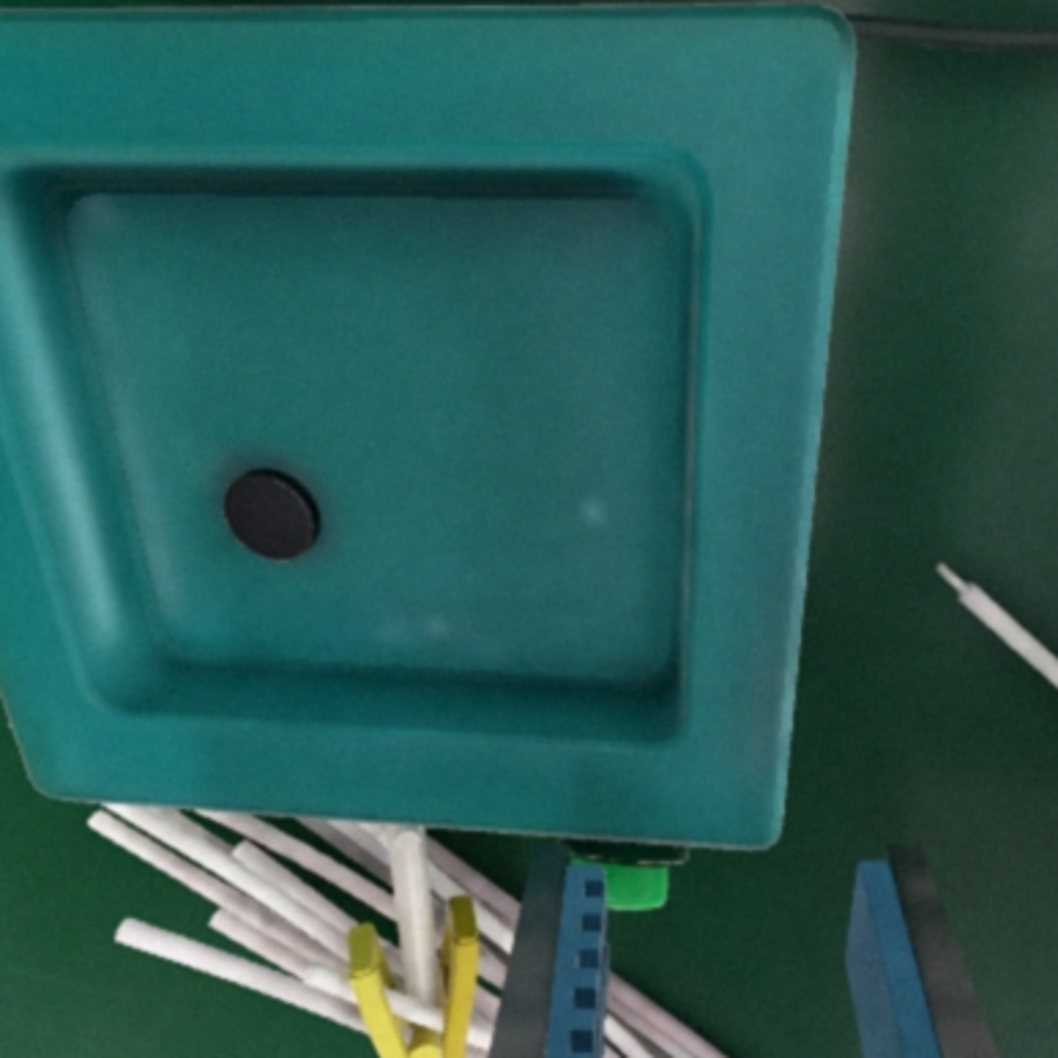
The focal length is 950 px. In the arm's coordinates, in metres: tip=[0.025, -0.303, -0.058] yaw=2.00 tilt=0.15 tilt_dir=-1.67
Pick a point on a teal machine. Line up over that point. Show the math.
Teal machine: at (414, 466)
Spot straight below the gripper: (735, 807)
Gap right in the picture ~ -0.040 m
Gap up in the picture ~ 0.038 m
Picture right, in the arm's axes = (cos(yaw), sin(yaw)) = (cos(2.00), sin(2.00)) = (-0.416, 0.909)
Picture up, in the arm's axes = (-sin(yaw), cos(yaw)) = (-0.909, -0.416)
Move = gap right * picture right + gap up * picture up = -0.040 * (-0.416, 0.909) + 0.038 * (-0.909, -0.416) = (-0.018, -0.052) m
Goal = tip + move = (0.025, -0.303) + (-0.018, -0.052) = (0.007, -0.355) m
Distance to move = sqrt((-0.018)**2 + (-0.052)**2) = 0.055 m
Lined up already (within 0.02 m)? 0.055 >= 0.02, so no
